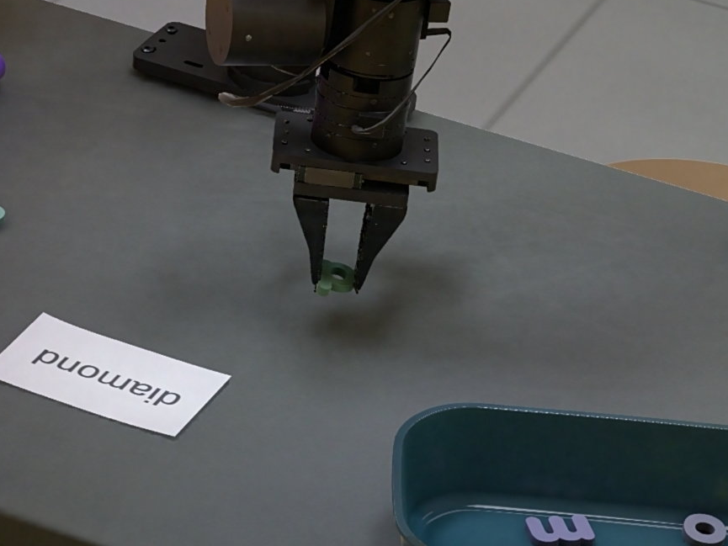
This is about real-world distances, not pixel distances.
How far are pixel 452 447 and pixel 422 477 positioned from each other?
25 millimetres

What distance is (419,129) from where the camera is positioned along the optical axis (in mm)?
1969

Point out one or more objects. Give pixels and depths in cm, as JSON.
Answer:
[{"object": "white word card", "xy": [172, 394], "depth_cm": 191.1}]

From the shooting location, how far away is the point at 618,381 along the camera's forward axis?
1983mm

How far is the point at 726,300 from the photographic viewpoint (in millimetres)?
2085

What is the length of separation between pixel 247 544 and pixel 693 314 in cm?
41.5

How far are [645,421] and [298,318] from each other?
27.9 centimetres

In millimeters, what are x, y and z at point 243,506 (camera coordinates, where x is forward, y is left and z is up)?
(1821, 70, -135)

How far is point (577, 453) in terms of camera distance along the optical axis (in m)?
1.83

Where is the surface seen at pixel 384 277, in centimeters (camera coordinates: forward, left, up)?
(206.3, -1.3, -0.3)

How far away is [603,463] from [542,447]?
3.8 cm

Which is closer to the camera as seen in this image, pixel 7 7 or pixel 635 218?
pixel 635 218

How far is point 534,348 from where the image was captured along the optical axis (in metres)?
2.01

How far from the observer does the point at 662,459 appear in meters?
1.84

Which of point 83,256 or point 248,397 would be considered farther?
point 83,256

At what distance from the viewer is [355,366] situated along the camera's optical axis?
6.446ft

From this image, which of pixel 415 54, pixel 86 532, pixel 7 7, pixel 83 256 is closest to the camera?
pixel 86 532

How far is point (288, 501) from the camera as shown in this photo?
1830 mm
